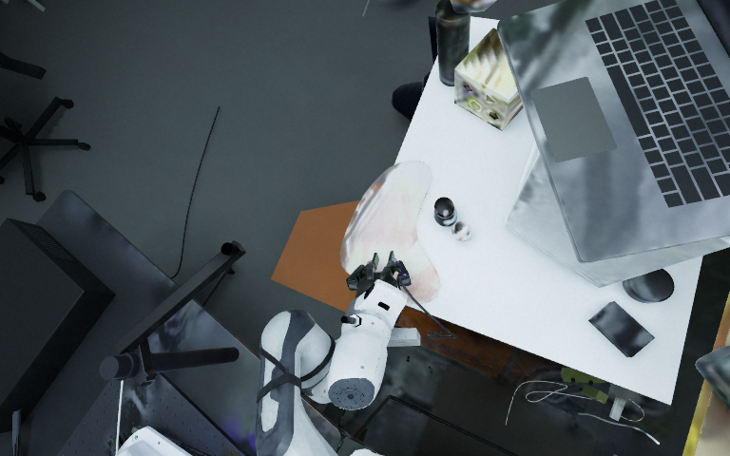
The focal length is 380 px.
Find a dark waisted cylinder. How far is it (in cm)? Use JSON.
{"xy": [446, 211], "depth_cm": 85.3}
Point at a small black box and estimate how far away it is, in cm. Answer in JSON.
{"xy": [635, 332], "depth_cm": 74.9}
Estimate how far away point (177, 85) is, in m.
2.13
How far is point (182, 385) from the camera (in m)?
0.84
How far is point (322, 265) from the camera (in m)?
1.64
